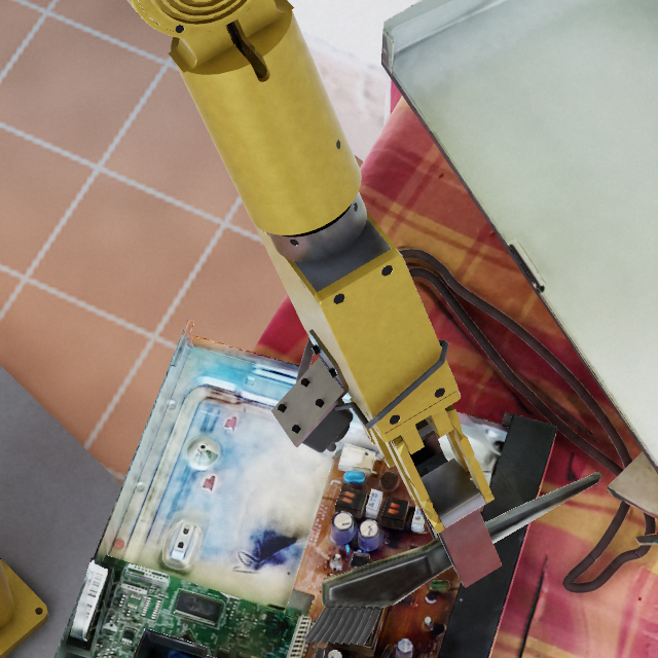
Operator: For this image, determine the depth of point (x=375, y=545).
Robot: Its depth is about 47 inches.
Operator: What depth would a depth sensor at the camera report for point (x=308, y=576)?
Robot: Close to 47 inches.
Operator: How far off is point (x=472, y=298) from whoever took this picture?
Robot: Roughly 50 inches from the viewpoint.
Operator: distance from point (x=512, y=476) to point (x=375, y=545)?
Robot: Around 3 inches, point to point.
Operator: I need the actual distance from point (x=161, y=455) to point (x=472, y=298), not the on-screen one.
Robot: Straight line: 8 inches.
Operator: Quick one: depth of point (x=512, y=476)?
Robot: Approximately 47 inches.
